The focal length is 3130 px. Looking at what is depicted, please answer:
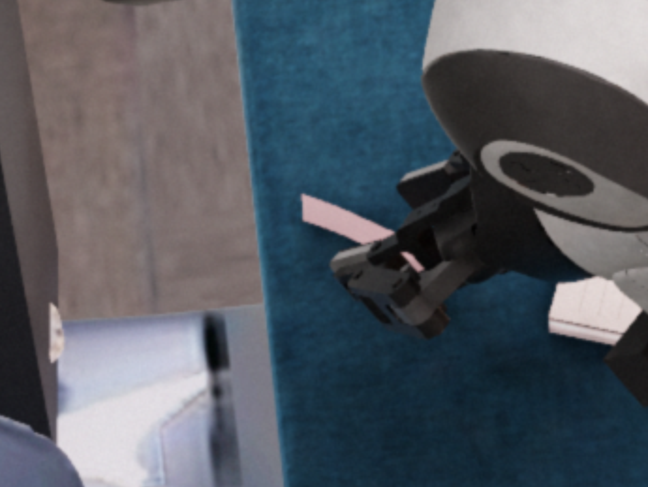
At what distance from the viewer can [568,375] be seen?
1.296 meters

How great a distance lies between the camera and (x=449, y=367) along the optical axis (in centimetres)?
129.9

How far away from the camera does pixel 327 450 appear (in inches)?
50.33

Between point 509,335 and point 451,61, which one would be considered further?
point 509,335

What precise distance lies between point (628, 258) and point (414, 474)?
190 mm

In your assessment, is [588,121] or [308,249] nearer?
[588,121]

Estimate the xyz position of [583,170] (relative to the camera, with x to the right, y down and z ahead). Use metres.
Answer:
(0.084, -0.024, 1.008)

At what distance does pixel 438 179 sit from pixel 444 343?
70 mm

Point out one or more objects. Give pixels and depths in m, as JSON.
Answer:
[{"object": "pale pink strip", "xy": [342, 222], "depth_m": 1.329}]

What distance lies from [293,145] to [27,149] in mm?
247

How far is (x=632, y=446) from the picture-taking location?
127.6 cm

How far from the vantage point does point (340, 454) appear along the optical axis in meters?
1.277

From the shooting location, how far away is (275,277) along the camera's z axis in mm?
1326

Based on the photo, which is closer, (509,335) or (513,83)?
(513,83)

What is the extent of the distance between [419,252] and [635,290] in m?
0.124

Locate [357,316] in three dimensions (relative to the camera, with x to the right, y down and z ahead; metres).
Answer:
(0.014, 0.031, 1.314)

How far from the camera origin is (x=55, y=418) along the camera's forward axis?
5.461 feet

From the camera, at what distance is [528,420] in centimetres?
128.4
